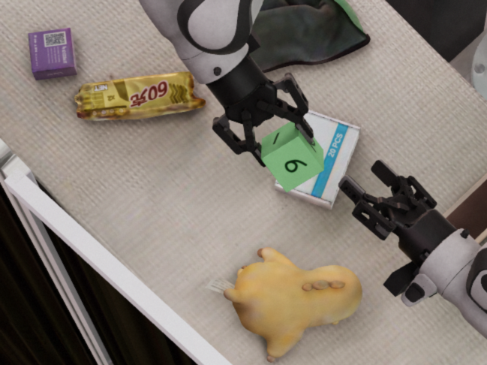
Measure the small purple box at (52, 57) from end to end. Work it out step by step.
Actual size ≈ 7.3 cm
Opposite edges: (49, 30), (55, 78)
Apparent size = sqrt((55 - 49)^2 + (78 - 30)^2) = 48 px
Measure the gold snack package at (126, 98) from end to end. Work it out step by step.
Actual size ≈ 17.8 cm
Opposite edges: (78, 105), (192, 90)
Apparent size = sqrt((192 - 78)^2 + (105 - 90)^2) = 115 px
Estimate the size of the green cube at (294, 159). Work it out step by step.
Actual size ≈ 9.1 cm
Opposite edges: (276, 129), (307, 180)
Apparent size = sqrt((307 - 276)^2 + (180 - 129)^2) = 60 px
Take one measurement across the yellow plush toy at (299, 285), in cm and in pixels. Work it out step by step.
Actual size ≈ 15.9 cm
Opposite edges: (241, 322), (331, 265)
Apparent size = sqrt((331 - 241)^2 + (322 - 265)^2) = 107 px
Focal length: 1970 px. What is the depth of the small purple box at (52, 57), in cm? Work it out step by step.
Distance from the camera = focal length * actual size / apparent size = 1970 * 7.3 / 48 = 299.6 cm
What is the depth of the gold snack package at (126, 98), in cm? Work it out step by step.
Distance from the camera = focal length * actual size / apparent size = 1970 * 17.8 / 115 = 304.9 cm
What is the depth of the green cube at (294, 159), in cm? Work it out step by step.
Distance from the camera = focal length * actual size / apparent size = 1970 * 9.1 / 60 = 298.8 cm
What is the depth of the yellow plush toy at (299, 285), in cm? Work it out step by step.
Distance from the camera = focal length * actual size / apparent size = 1970 * 15.9 / 107 = 292.7 cm
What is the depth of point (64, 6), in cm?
311.2
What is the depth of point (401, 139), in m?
3.028
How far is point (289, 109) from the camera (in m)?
2.821
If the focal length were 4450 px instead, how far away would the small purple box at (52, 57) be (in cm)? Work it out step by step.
Distance from the camera = focal length * actual size / apparent size = 4450 * 7.3 / 48 = 676.8 cm
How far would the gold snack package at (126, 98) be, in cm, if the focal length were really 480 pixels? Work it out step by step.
Distance from the camera = focal length * actual size / apparent size = 480 * 17.8 / 115 = 74.3 cm
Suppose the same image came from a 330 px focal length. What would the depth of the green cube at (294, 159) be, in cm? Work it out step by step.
Distance from the camera = focal length * actual size / apparent size = 330 * 9.1 / 60 = 50.0 cm
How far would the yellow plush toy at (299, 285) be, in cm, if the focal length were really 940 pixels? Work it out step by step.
Distance from the camera = focal length * actual size / apparent size = 940 * 15.9 / 107 = 139.7 cm
